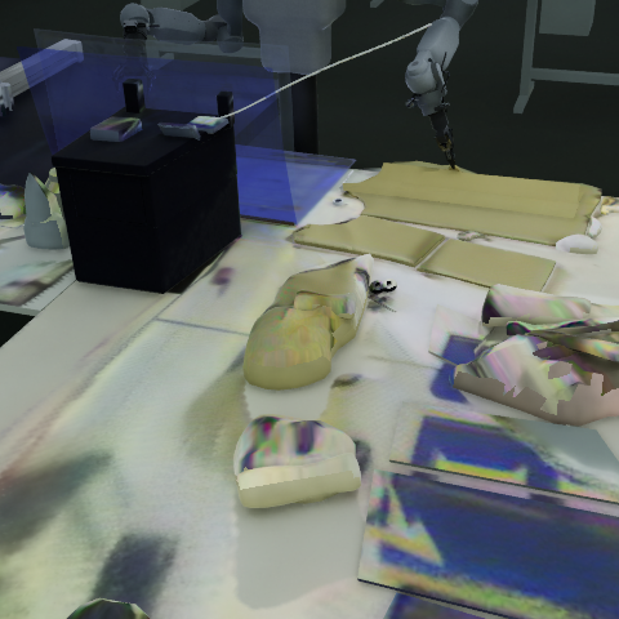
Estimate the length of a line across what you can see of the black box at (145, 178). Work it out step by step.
Real size ≈ 57.1 cm
Opposite edges: (139, 78), (152, 292)
Size in the image = √((152 − 139)² + (292 − 78)²) = 214 px
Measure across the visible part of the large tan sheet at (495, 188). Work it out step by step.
Real size ≈ 60.9 cm
Opposite edges: (377, 175), (580, 199)
Size in the image = √((580 − 377)² + (199 − 175)²) = 204 px
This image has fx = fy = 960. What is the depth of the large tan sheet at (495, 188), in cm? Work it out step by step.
Distance = focal length × real size / size in the image = 960 × 60.9 / 204 = 286.6 cm
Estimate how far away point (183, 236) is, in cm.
242.6
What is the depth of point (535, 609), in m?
1.522
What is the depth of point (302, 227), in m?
2.689
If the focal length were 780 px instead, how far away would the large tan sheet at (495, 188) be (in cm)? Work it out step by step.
Distance = focal length × real size / size in the image = 780 × 60.9 / 204 = 232.9 cm
